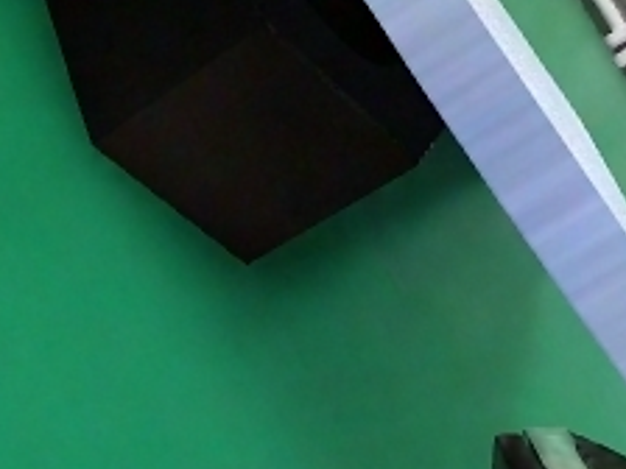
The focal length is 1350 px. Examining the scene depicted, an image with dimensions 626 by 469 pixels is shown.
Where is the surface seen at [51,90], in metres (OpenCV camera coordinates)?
(-0.055, -0.031, 0.283)

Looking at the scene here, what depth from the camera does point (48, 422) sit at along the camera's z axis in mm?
234

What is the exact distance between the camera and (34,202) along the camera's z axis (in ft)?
0.852

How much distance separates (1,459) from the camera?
0.220m

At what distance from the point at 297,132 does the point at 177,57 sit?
3.0cm

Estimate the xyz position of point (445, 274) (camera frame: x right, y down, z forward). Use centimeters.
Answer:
(3.7, 1.1, 40.1)

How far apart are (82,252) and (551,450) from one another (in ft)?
0.569

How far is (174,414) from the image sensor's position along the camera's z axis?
26.5cm

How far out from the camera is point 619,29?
68.3cm

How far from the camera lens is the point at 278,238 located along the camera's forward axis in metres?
0.305

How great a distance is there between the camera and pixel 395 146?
0.939ft

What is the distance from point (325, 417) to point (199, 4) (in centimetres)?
9.9

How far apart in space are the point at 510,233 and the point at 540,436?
1.173ft

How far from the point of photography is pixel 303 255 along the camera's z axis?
1.108 feet

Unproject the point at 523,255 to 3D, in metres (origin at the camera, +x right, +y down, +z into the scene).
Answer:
(0.068, 0.007, 0.459)

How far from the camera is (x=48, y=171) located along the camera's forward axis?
0.268 m
